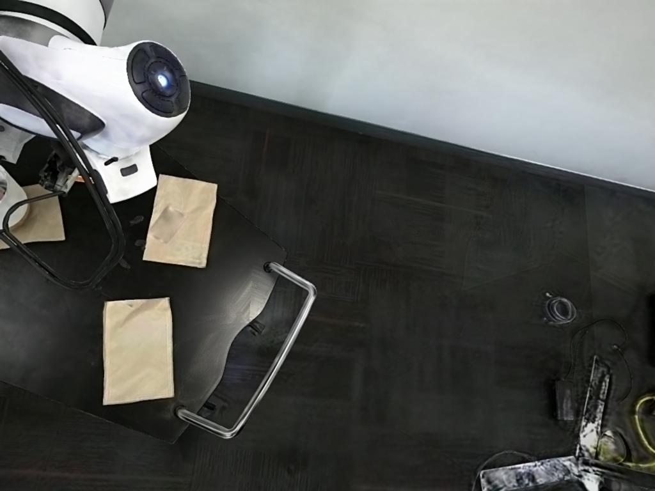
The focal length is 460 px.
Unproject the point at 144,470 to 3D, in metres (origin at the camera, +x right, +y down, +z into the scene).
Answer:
(-0.625, 0.772, 1.584)

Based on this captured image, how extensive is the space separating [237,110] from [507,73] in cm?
109.2

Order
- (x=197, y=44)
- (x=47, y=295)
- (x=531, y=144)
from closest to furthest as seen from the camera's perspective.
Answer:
(x=47, y=295)
(x=197, y=44)
(x=531, y=144)

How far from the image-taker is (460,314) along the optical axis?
205.1cm

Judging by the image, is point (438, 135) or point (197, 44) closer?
point (197, 44)

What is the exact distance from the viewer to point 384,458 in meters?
1.809

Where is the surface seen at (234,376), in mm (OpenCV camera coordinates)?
(-349, 491, 1736)

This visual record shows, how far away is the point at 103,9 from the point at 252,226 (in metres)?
0.476

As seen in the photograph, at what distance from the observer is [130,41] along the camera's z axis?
5.498 feet

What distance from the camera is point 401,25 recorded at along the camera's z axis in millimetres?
1480

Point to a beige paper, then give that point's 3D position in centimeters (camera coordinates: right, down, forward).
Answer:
(175, 243), at (-27.2, -0.3, 82.9)

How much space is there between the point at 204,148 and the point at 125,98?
1572mm

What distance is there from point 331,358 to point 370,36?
1.197 m

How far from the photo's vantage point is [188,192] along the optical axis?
0.859m

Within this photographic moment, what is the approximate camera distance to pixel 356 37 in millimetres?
1548

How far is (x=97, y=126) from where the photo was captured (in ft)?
1.435

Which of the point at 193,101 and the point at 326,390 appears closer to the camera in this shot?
the point at 326,390

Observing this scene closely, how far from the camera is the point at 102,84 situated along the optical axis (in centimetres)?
40.6
